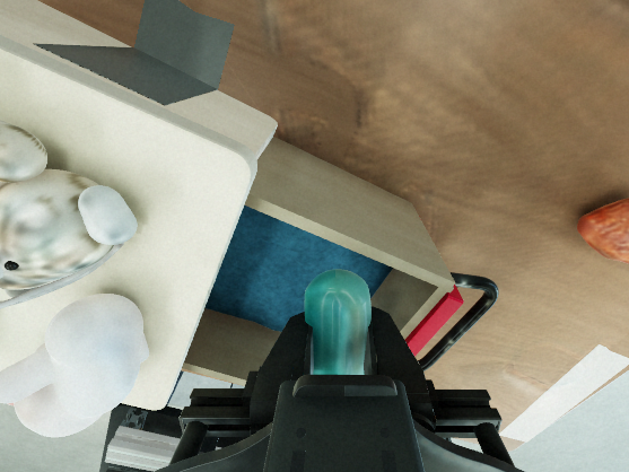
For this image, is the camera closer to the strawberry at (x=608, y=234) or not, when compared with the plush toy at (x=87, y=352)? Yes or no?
no

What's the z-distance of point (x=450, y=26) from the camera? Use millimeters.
~149 millimeters

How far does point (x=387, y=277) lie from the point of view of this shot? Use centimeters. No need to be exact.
~18 centimeters

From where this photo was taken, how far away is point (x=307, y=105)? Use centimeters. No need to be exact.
~17 centimeters

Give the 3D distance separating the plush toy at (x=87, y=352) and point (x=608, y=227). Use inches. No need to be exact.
~11 inches

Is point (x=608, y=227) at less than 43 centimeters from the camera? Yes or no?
yes

